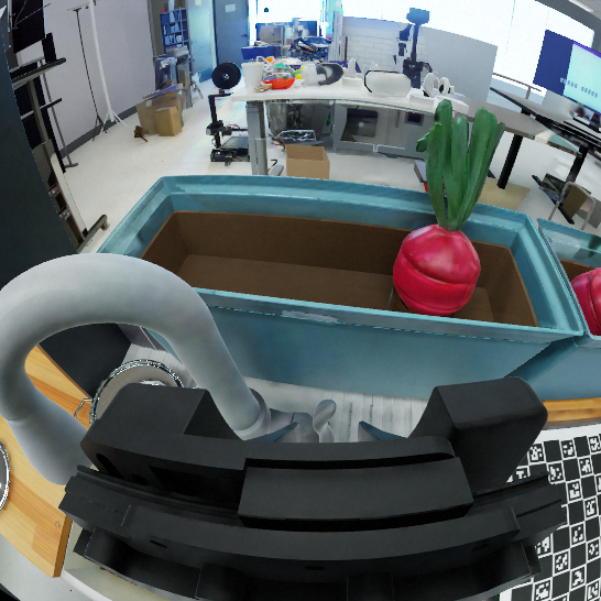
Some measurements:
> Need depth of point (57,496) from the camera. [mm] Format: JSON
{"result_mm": 184}
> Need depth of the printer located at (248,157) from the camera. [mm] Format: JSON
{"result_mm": 1840}
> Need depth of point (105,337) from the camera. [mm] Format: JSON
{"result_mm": 255}
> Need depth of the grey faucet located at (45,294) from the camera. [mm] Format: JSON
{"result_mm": 58}
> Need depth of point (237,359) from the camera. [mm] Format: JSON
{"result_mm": 196}
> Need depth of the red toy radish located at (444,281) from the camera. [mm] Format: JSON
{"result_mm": 140}
